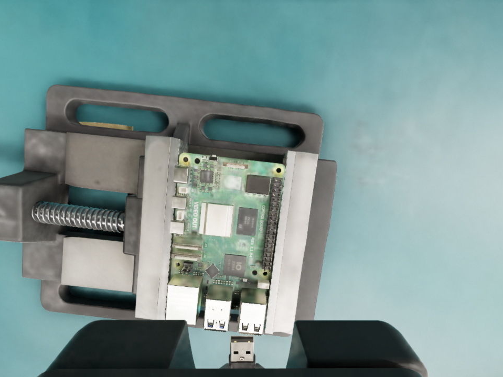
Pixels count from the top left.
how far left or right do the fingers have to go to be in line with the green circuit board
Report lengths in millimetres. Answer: left 4 millimeters
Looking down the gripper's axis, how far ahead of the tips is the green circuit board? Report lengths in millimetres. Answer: approximately 21 millimeters
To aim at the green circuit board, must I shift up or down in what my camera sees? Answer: up
